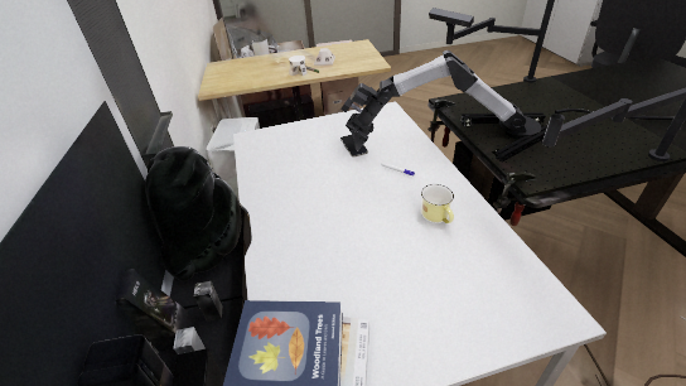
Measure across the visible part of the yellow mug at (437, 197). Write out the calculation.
Physical size ≈ 11.8 cm
Edges: (437, 184), (437, 221)
Size in the image = 221 - 184 = 37 px
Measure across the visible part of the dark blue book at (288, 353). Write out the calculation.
Physical size ≈ 23.9 cm
Edges: (232, 351), (341, 355)
Size in the image = √((341 - 232)² + (355 - 351)²) = 109 px
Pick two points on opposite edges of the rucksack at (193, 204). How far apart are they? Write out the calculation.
Physical size ≈ 46.4 cm
Edges: (179, 146), (209, 269)
Size in the image = √((209 - 179)² + (269 - 146)²) = 127 px
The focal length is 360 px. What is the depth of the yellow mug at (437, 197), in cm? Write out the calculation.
Depth = focal length · physical size / size in the image = 360 · 11.8 / 37 = 114.8 cm
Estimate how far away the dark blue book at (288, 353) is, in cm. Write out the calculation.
Depth = focal length · physical size / size in the image = 360 · 23.9 / 109 = 78.9 cm
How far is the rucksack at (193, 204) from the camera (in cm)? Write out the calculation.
Depth = focal length · physical size / size in the image = 360 · 46.4 / 127 = 131.5 cm
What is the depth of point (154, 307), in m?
1.037
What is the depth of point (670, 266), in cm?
171.8
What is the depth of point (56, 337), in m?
0.715
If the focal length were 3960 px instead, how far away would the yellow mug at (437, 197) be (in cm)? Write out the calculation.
Depth = focal length · physical size / size in the image = 3960 · 11.8 / 37 = 1262.9 cm
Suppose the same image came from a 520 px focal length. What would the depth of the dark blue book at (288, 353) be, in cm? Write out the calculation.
Depth = focal length · physical size / size in the image = 520 · 23.9 / 109 = 114.0 cm
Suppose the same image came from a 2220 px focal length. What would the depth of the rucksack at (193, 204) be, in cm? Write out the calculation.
Depth = focal length · physical size / size in the image = 2220 · 46.4 / 127 = 811.1 cm
